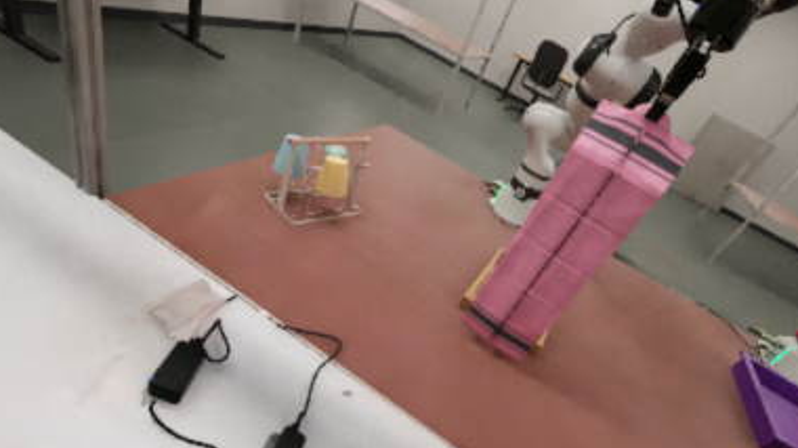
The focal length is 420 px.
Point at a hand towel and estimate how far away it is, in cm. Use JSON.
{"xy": [574, 226], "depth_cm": 72.9}
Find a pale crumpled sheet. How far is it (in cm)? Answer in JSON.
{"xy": [183, 314], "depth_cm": 69.2}
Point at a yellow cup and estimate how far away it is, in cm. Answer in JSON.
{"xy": [328, 175], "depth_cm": 98.9}
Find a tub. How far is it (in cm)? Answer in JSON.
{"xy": [767, 392], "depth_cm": 127.0}
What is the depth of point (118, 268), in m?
0.722
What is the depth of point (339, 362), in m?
0.747
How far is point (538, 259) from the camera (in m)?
0.782
